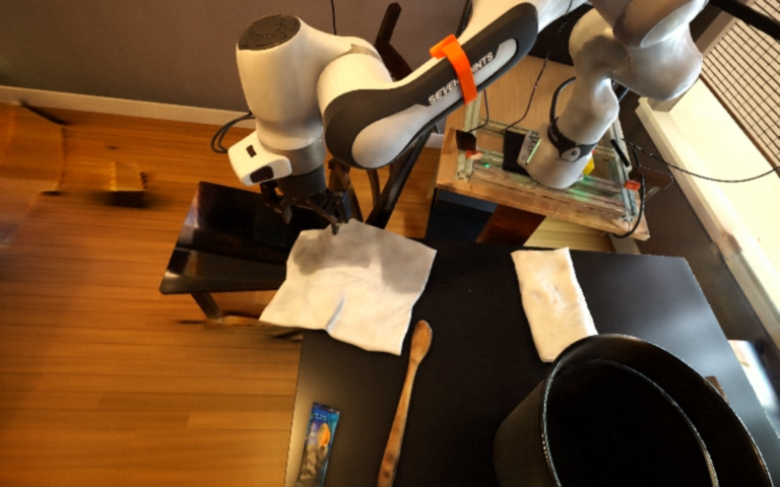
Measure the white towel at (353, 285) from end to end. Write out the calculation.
Actual span ≈ 28.4 cm
Edges: (286, 262), (412, 306)
Apparent span = √((412 − 286)² + (306 − 262)²) = 133 px
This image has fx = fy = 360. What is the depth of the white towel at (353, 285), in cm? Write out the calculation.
Distance from the camera = focal length × actual span / apparent span = 360 × 28.4 / 133 = 76.9 cm
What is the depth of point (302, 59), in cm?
39.5
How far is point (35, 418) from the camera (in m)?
1.19
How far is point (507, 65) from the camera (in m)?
0.40
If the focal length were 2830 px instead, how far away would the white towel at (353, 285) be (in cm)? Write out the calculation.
Distance from the camera = focal length × actual span / apparent span = 2830 × 28.4 / 133 = 604.3 cm
